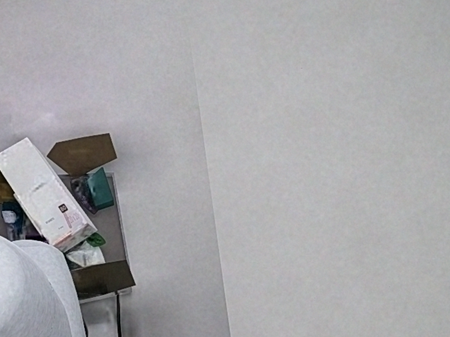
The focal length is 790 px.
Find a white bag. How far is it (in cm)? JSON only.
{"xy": [88, 255], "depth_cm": 171.4}
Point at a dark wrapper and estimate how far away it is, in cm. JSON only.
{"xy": [87, 200], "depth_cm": 179.7}
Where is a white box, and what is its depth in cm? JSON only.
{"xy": [64, 234], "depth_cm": 166.9}
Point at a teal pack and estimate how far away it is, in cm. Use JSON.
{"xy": [99, 187], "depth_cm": 181.4}
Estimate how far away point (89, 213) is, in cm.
182.2
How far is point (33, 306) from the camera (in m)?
0.61
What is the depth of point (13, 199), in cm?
177.8
